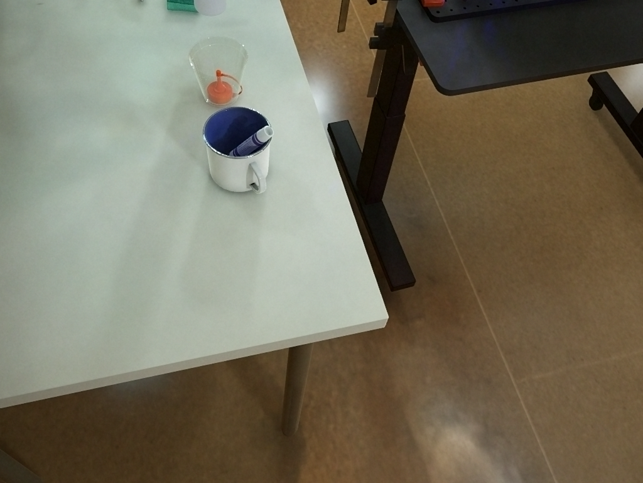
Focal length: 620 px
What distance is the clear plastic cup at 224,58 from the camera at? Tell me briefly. Approximately 102 centimeters.
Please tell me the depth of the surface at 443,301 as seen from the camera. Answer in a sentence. I'd say 168 centimeters.
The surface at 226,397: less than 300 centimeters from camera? yes
